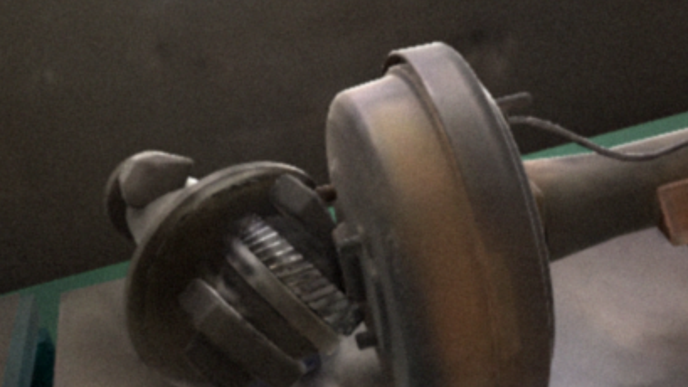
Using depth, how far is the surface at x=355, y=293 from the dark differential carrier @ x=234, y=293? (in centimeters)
Approximately 8.9 cm
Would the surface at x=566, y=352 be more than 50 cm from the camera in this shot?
Yes
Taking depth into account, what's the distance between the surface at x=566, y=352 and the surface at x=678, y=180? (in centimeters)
Approximately 18.1 cm
